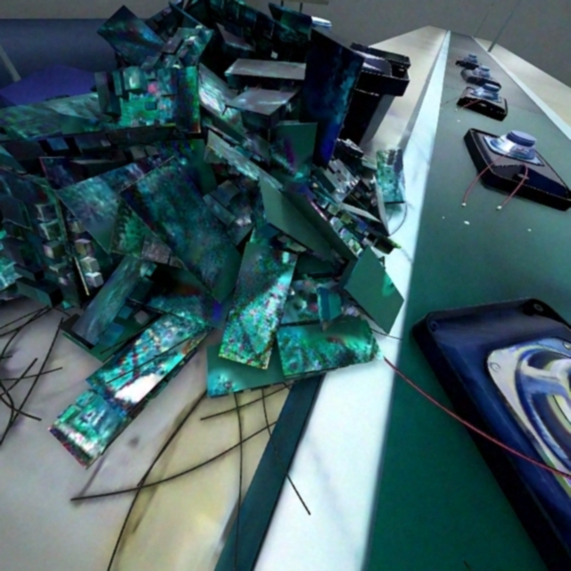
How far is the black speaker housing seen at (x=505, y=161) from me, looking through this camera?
roughly 42 cm

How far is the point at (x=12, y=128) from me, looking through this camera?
roughly 13 cm

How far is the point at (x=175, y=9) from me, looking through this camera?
roughly 17 cm

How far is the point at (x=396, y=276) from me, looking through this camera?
roughly 23 cm

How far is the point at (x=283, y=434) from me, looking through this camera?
roughly 14 cm

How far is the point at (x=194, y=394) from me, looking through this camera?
roughly 15 cm

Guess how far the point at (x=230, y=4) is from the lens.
roughly 15 cm

